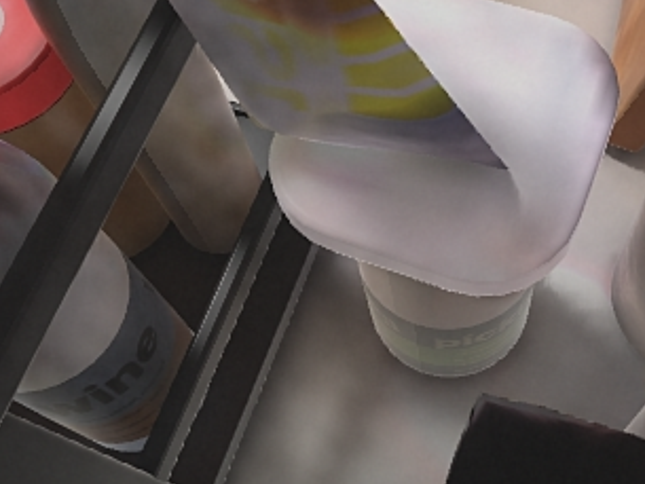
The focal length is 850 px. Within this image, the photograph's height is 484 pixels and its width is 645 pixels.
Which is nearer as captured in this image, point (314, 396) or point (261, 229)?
point (261, 229)

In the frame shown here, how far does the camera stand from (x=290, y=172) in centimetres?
25.5

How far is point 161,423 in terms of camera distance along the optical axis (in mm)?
312

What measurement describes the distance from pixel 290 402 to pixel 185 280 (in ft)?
0.254

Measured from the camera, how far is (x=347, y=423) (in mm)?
386

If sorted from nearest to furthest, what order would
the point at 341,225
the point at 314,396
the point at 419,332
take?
the point at 341,225
the point at 419,332
the point at 314,396

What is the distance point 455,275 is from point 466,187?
28 mm

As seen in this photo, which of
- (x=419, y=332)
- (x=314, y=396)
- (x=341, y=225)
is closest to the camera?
(x=341, y=225)

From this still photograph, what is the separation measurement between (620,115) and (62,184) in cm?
27.4

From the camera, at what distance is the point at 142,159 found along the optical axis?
334mm

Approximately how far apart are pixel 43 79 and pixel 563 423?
20.8cm

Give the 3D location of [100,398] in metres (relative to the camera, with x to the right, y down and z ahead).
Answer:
(-0.077, 0.055, 0.306)

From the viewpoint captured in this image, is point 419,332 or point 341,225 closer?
point 341,225

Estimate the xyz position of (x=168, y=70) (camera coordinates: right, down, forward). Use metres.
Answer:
(-0.041, -0.046, 0.237)

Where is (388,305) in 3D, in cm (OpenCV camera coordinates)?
(2.5, 2.4, 32.5)

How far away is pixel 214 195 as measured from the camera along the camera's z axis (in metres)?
0.362

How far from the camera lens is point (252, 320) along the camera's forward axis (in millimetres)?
398

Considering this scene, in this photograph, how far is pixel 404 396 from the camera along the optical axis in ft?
1.271

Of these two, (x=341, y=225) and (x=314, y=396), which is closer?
(x=341, y=225)

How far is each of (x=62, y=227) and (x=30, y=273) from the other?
0.013 m

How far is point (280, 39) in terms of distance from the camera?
0.207 metres

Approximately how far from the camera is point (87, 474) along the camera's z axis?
256 millimetres

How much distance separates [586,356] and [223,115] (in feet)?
0.641
